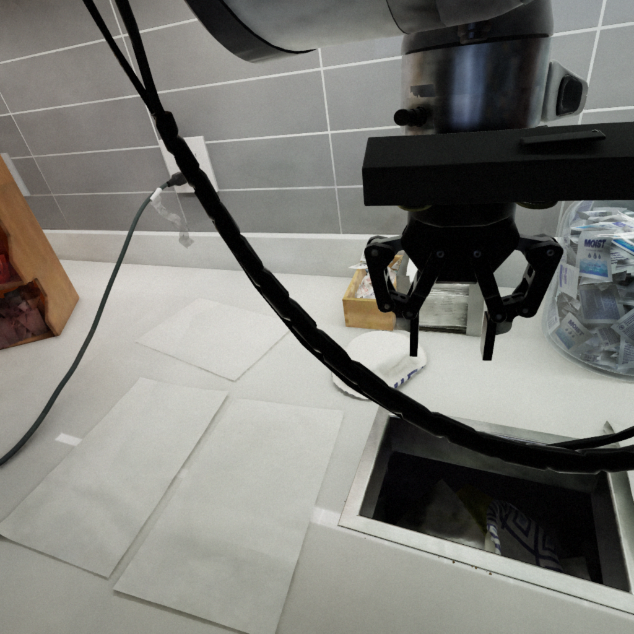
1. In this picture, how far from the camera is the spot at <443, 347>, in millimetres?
680 millimetres
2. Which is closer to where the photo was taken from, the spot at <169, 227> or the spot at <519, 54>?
The spot at <519, 54>
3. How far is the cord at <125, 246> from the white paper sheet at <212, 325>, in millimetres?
227 millimetres
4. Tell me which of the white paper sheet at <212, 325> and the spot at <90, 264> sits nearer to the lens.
The white paper sheet at <212, 325>
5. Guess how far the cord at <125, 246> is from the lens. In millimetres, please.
800 millimetres
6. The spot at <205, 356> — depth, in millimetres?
747 millimetres
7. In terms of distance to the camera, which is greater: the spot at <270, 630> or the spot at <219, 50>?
The spot at <219, 50>
